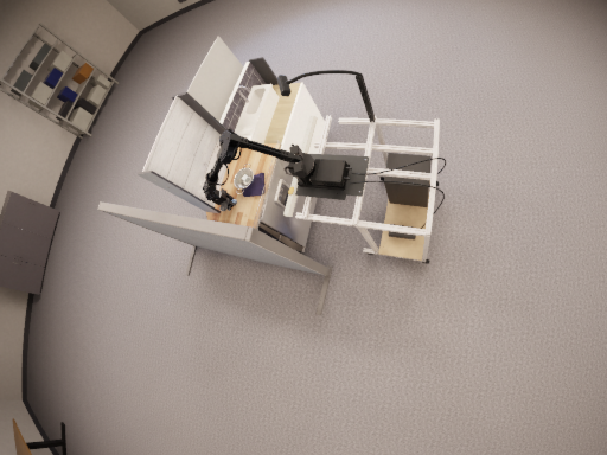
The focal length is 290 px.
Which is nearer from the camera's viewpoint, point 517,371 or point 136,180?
point 517,371

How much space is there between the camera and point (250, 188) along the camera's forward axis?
1.199m

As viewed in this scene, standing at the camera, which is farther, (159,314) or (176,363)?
(159,314)

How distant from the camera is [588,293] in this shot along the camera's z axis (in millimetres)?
1008

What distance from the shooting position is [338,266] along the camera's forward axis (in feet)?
5.252

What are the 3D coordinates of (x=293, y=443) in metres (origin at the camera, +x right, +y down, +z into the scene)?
(-0.058, 1.254, 1.376)

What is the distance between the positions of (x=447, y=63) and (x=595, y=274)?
1.682 meters

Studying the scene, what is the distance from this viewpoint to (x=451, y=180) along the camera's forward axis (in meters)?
1.489

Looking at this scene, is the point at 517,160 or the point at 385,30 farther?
the point at 385,30

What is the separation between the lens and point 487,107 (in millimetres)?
1505

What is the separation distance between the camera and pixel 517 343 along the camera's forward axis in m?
1.120

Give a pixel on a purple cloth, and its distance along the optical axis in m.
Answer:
[248, 192], 1.200 m

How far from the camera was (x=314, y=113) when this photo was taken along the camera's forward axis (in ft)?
5.368

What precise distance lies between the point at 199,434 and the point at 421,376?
1.519 m

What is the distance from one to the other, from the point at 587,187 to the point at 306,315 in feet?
6.108

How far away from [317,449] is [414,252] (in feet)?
4.017

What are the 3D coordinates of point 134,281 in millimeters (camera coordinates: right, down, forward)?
(-1451, 463, 2199)

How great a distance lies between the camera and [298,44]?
2289 mm
